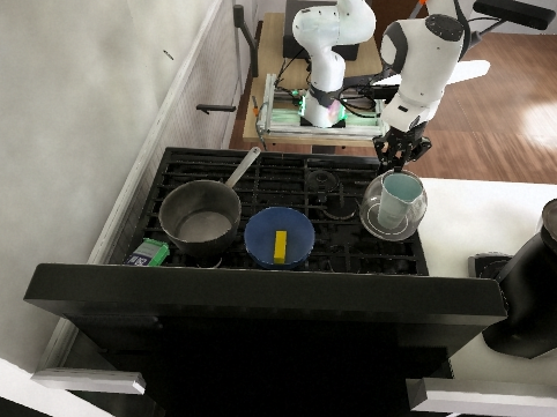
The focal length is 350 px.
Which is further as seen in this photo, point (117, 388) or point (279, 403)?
point (279, 403)

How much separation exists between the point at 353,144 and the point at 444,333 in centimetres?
83.1

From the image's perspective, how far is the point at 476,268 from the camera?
2.755 ft

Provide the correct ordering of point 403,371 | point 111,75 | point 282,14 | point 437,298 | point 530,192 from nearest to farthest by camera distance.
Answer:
point 437,298
point 403,371
point 111,75
point 530,192
point 282,14

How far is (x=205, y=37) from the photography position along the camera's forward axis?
1751 millimetres

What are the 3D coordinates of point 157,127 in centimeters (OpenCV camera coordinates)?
(-41.6, -27.9, 120.5)

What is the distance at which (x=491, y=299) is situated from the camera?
539 millimetres

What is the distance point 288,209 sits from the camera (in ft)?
2.88

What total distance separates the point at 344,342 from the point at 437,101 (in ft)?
1.65

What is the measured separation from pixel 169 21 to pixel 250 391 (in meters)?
1.29

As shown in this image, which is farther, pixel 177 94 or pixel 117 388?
pixel 177 94

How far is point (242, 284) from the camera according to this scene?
0.55 meters

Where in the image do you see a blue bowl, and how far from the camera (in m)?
[259, 251], 0.869 m

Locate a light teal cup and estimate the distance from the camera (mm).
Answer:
(410,188), 839 mm

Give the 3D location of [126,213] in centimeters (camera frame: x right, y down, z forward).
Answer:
(-43.8, 1.3, 101.2)

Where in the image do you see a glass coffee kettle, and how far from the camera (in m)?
[386, 222], 0.810 m

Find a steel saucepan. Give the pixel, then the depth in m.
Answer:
[210, 209], 0.951 m

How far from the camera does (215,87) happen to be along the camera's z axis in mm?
2073

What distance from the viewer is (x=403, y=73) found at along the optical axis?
67.7 cm

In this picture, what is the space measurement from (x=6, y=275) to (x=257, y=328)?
1.458ft

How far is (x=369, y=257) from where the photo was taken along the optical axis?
0.87 meters
